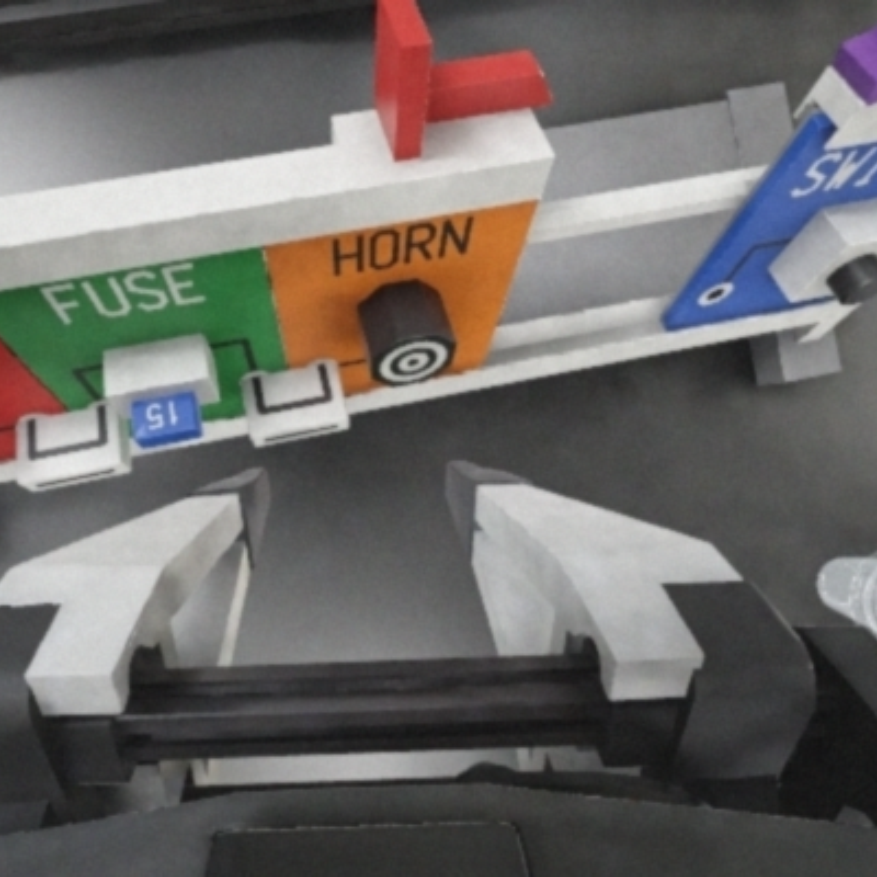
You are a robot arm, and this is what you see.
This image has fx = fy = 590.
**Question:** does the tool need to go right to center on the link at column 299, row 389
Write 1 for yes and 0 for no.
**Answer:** 0

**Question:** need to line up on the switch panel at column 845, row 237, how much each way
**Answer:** right 0.162 m / up 0.053 m

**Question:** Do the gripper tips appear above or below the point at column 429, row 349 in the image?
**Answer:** below

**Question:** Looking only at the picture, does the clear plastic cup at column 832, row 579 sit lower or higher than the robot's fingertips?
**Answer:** lower

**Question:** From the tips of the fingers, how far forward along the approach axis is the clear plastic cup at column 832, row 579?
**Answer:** 0.080 m

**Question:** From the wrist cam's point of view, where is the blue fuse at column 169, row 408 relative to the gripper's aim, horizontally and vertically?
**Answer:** left 0.058 m / up 0.008 m

